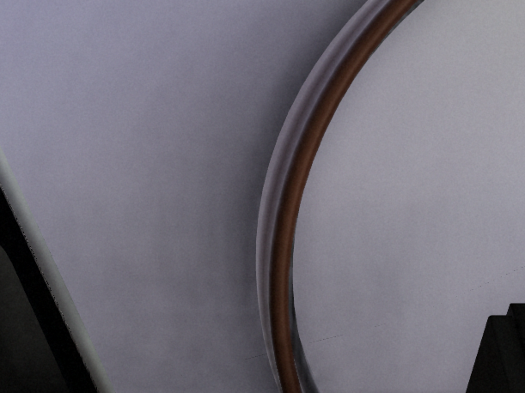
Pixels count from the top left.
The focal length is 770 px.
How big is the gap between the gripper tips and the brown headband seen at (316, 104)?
Roughly 0.041m.
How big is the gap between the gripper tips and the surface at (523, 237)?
Roughly 0.071m.
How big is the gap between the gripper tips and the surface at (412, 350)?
Roughly 0.058m.
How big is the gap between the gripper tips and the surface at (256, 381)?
Roughly 0.049m.
